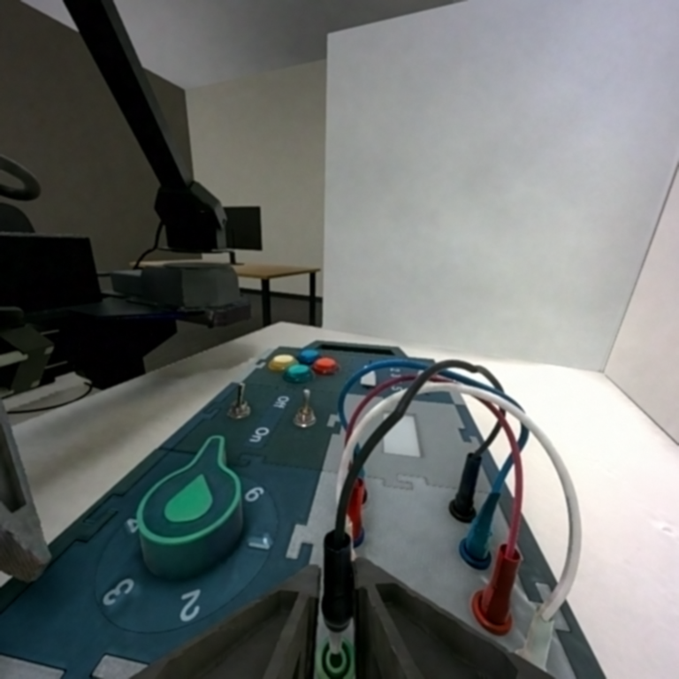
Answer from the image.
would 60 millimetres of forward travel leave the gripper short of the blue wire seen at column 385, row 365
(Y/N)
N

How much should the end effector move right or left, up or down, and forward or back to get to the red wire plug seen at column 492, row 608? In millimeters, please.
56 millimetres right; 25 millimetres down; 24 millimetres forward

How far should the fingers shift up or down, in the wrist frame, to be in line with the blue wire seen at column 385, row 365? In millimeters, please.
62 millimetres up

how much do i slide the jaws over and up or down so they're lined up on the pinkish-red wire seen at column 508, row 433
In millimeters, please.
62 millimetres right; 38 millimetres up

